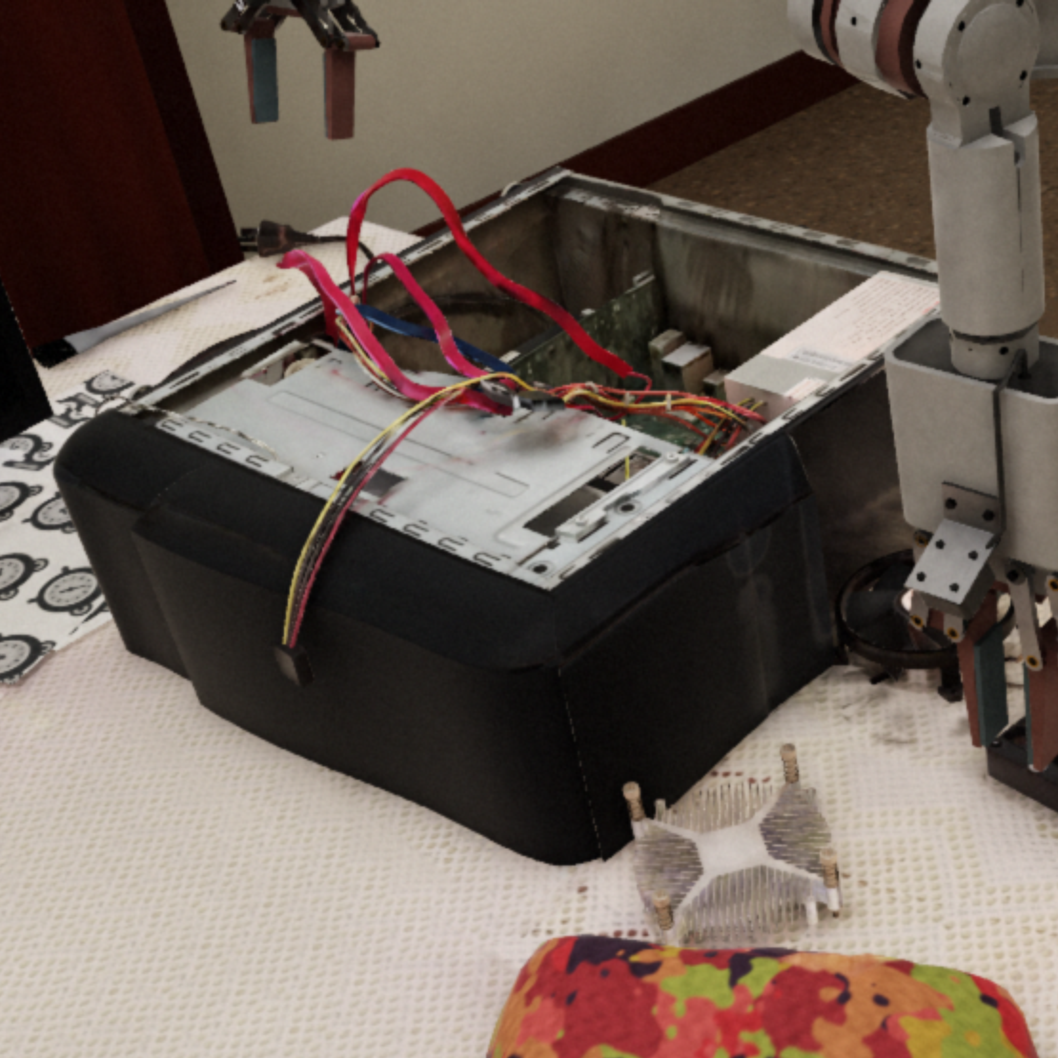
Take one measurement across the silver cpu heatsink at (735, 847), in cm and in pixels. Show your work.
Real size ~ 9.1 cm
Edge pixels: (633, 871), (828, 827)
Size in the image = sqrt((828 - 633)**2 + (871 - 827)**2) = 200 px
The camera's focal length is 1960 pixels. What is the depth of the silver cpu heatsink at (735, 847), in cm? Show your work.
Distance from the camera = focal length * real size / size in the image = 1960 * 9.1 / 200 = 89.2 cm
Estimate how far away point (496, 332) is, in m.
1.286
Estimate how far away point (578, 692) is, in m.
0.874
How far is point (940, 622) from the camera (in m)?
0.864
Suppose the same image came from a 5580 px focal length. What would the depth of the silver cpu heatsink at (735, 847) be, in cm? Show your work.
Distance from the camera = focal length * real size / size in the image = 5580 * 9.1 / 200 = 253.9 cm
